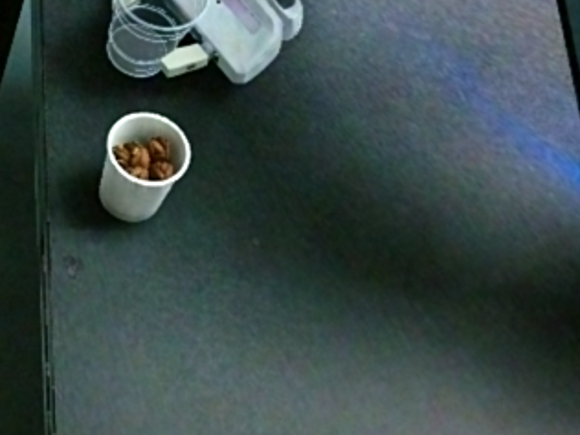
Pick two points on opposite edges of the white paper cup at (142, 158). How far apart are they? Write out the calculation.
Actual size ≈ 11.5 cm
Edges: (114, 216), (164, 117)
Size in pixels = √((164 − 114)² + (216 − 117)²) = 111 px
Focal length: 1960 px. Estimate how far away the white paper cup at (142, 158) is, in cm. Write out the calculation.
Distance from the camera = focal length × actual size ÷ size in pixels = 1960 × 11.5 ÷ 111 = 203.1 cm
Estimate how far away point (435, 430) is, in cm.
192.6
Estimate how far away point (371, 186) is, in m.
2.066
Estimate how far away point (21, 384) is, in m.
2.732
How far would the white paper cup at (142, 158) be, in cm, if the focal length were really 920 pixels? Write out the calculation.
Distance from the camera = focal length × actual size ÷ size in pixels = 920 × 11.5 ÷ 111 = 95.3 cm
